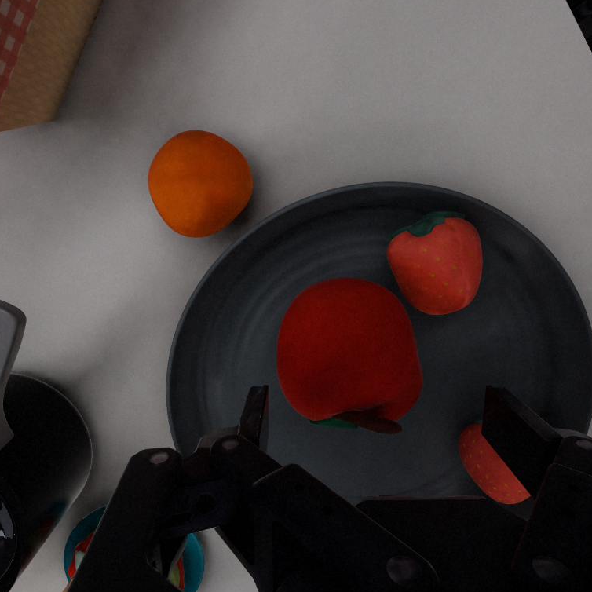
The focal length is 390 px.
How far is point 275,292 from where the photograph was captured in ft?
0.804

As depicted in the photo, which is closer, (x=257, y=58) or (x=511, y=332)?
(x=257, y=58)

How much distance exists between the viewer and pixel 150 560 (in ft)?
0.264

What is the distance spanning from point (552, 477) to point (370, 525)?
0.047 m

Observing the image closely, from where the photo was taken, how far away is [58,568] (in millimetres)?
299

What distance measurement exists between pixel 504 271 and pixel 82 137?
0.267 m

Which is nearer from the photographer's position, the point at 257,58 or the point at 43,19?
the point at 43,19

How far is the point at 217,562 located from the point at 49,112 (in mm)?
324

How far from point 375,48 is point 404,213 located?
95 mm

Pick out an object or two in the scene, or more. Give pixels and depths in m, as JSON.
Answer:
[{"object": "orange fruit", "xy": [206, 166], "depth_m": 0.195}, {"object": "toy apple", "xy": [352, 323], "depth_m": 0.178}, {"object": "toy strawberry", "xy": [451, 243], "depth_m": 0.193}]

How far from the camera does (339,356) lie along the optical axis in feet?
0.574

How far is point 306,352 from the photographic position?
0.602 ft

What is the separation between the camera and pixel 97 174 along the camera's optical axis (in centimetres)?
23.9

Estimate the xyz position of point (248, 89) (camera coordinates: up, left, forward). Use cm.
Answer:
(12.1, 2.8, 22.9)

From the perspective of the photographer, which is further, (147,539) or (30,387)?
(30,387)

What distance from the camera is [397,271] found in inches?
8.21

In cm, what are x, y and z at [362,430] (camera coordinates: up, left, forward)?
(-9.1, -4.5, 26.5)

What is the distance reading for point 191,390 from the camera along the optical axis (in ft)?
0.808
